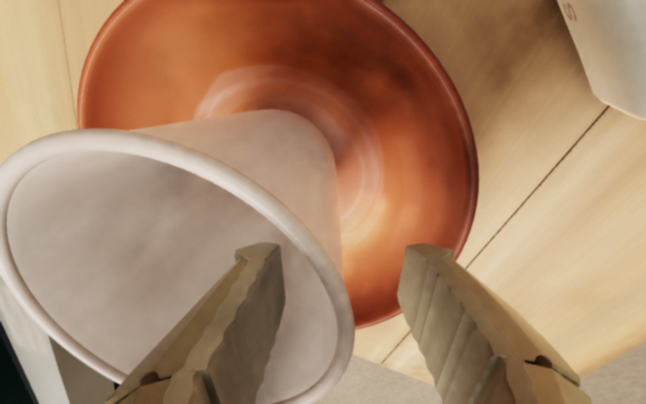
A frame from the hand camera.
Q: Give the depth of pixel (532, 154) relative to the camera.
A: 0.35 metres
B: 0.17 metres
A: B
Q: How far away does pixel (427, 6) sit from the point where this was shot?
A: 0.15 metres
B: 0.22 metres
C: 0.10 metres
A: A
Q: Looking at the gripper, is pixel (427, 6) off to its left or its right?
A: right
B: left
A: A
